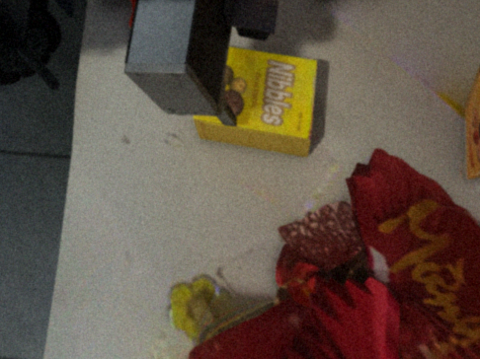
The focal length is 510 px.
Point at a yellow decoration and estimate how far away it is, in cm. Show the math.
Location: (190, 302)
Edges: (178, 326), (198, 279)
Size in the image = √((198 − 178)² + (326 − 279)²) = 51 px
Physical size ≈ 5.4 cm
Depth = focal length × physical size ÷ size in the image = 510 × 5.4 ÷ 51 = 54.0 cm
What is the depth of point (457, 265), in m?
0.480
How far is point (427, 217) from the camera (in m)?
0.507
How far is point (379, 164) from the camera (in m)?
0.538
